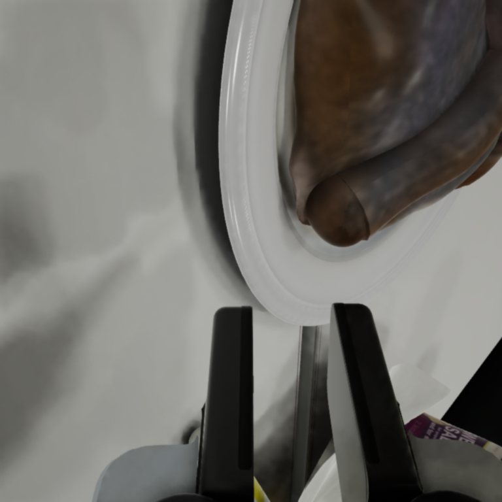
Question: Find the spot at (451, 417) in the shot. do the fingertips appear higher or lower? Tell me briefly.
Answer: The fingertips are higher in the shot.

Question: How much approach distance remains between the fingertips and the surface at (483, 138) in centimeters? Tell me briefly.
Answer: Estimated 7.8 centimeters.

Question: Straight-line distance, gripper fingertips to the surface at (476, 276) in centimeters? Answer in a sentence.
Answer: The fingertips are 33.6 centimeters from the surface at (476, 276).

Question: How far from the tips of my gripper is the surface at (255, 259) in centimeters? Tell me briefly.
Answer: 5.6 centimeters from the fingertips.

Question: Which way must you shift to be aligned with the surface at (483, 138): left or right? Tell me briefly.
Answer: My answer: right.

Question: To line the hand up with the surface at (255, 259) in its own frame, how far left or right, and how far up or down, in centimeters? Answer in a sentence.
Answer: The sideways and vertical offset from the gripper's axis to the surface at (255, 259) is 0.6 centimeters left and 1.5 centimeters down.

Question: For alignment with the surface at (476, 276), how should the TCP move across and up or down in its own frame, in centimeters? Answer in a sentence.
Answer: The alignment correction needed for the surface at (476, 276) in gripper coordinates is 14.7 centimeters right and 15.6 centimeters down.

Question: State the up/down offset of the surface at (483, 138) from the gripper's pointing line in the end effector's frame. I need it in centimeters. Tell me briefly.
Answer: Around 1.0 centimeters up, I think.

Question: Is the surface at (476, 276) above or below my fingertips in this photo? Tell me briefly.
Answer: In the photo, the surface at (476, 276) is above the fingertips.

